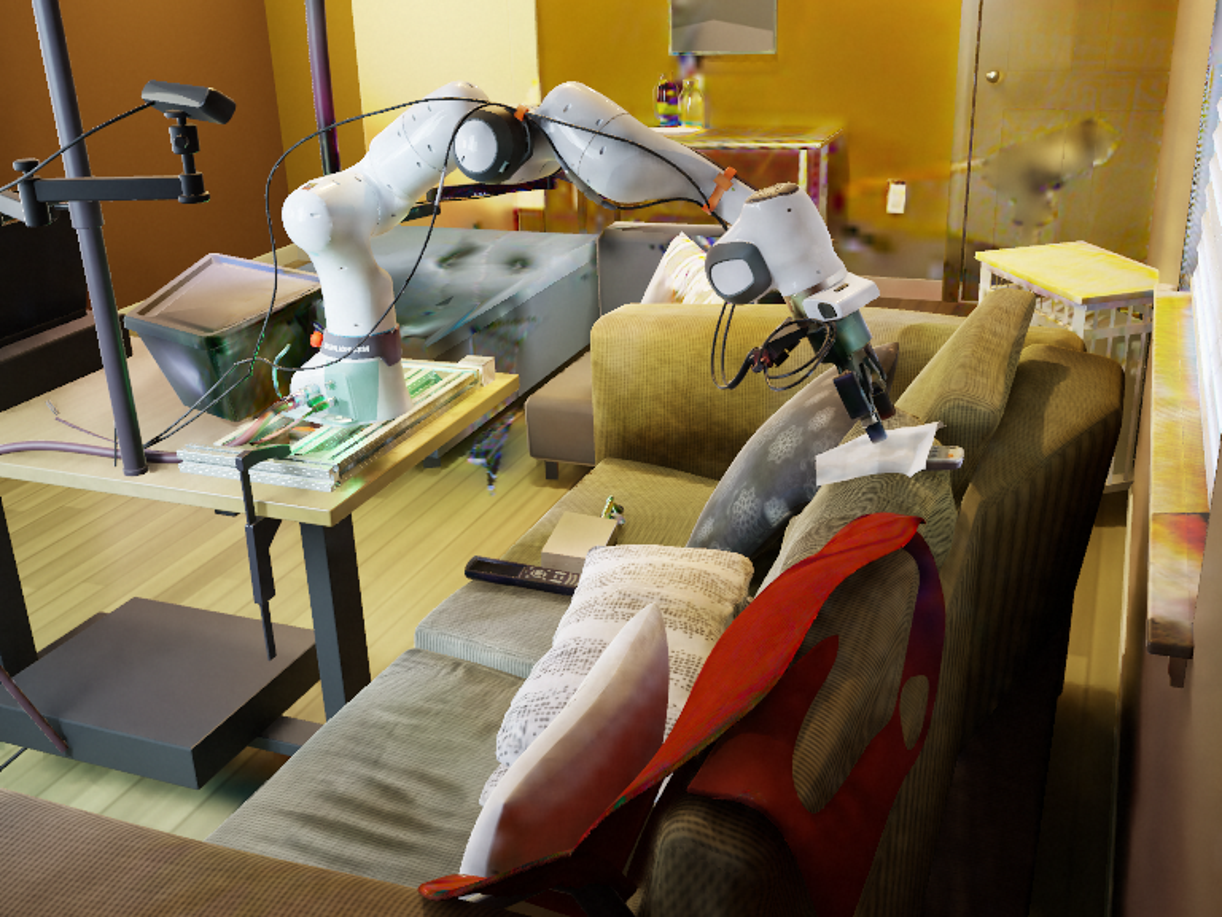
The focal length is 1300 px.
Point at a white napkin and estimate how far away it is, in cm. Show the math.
Pixel: (902, 446)
Opposite edges: (816, 467), (930, 448)
Size in the image = √((930 − 816)² + (467 − 448)²) = 116 px
Actual size ≈ 14.9 cm
Depth = focal length × actual size / size in the image = 1300 × 14.9 / 116 = 167.0 cm
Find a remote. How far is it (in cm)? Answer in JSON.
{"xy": [502, 569], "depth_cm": 224.4}
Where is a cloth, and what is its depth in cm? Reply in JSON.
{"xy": [764, 693], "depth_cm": 107.0}
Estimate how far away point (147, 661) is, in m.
2.591
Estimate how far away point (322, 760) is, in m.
1.803
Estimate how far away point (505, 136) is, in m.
1.755
